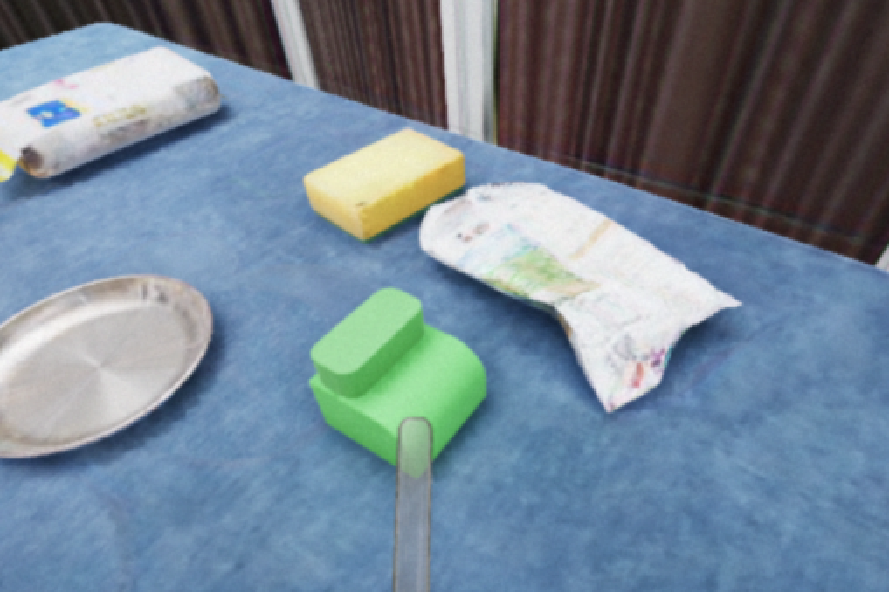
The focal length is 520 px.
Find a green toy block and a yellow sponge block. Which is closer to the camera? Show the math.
Green toy block: pixel (379, 355), depth ≈ 24.0 cm
Yellow sponge block: pixel (369, 177), depth ≈ 38.1 cm
Comparison: 24.0 < 38.1
Closer: green toy block
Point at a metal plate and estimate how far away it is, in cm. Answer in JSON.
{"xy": [133, 364], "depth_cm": 30.8}
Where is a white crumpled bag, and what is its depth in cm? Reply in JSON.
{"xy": [608, 294], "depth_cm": 29.1}
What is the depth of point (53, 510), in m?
0.248
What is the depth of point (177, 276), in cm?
36.2
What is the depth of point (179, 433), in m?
0.275
